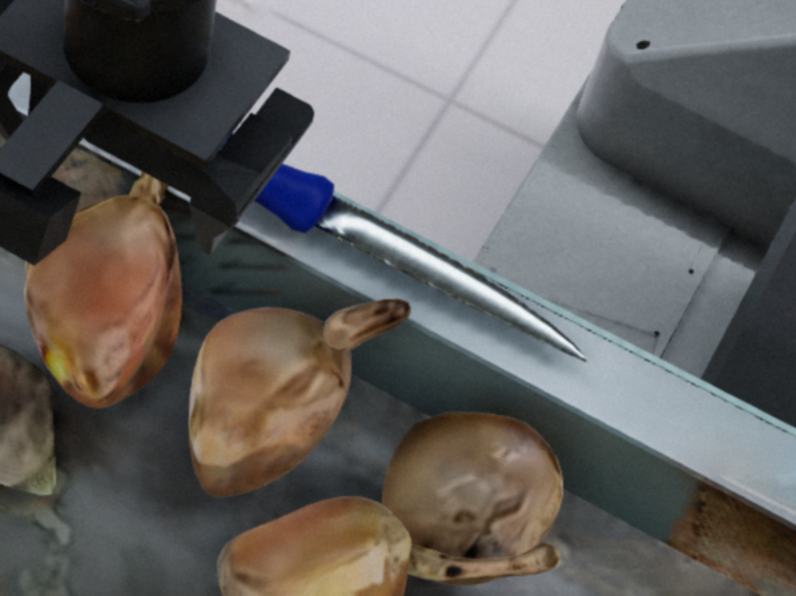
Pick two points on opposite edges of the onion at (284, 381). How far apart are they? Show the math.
Real span ≈ 6.7 cm
Edge pixels: (211, 329), (335, 417)
Apparent span = √((335 − 211)² + (417 − 329)²) = 152 px
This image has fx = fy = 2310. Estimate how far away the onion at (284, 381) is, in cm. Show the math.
Distance from the camera = focal length × real span / apparent span = 2310 × 6.7 / 152 = 101.8 cm
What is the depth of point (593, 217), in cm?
176.2
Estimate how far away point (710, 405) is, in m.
1.02
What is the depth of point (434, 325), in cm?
102.2
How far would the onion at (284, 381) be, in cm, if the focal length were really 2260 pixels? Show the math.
Distance from the camera = focal length × real span / apparent span = 2260 × 6.7 / 152 = 99.6 cm
